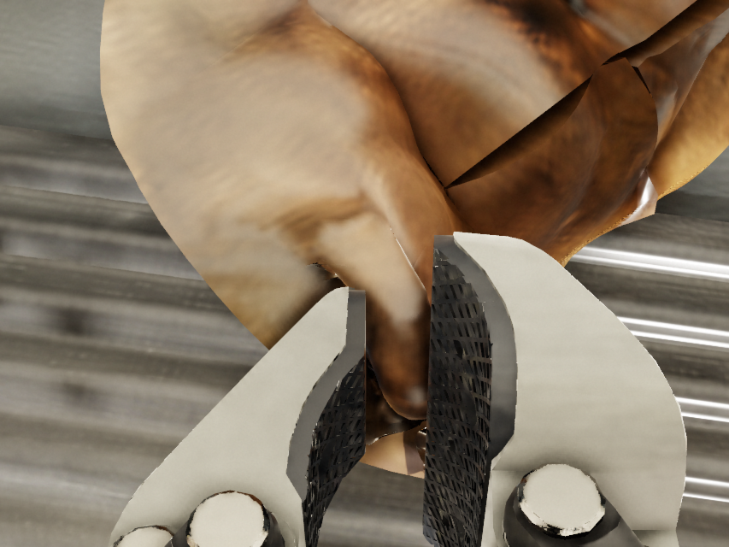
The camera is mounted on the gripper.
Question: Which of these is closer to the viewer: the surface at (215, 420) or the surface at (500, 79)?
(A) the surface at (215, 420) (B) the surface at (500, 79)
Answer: (A) the surface at (215, 420)

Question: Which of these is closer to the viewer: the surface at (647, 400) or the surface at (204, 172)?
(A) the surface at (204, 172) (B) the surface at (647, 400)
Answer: (B) the surface at (647, 400)

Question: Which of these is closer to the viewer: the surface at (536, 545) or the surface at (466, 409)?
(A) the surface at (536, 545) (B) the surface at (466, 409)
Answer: (A) the surface at (536, 545)

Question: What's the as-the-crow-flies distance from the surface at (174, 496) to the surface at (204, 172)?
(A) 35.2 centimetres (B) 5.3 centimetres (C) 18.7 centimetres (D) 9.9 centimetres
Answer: (B) 5.3 centimetres

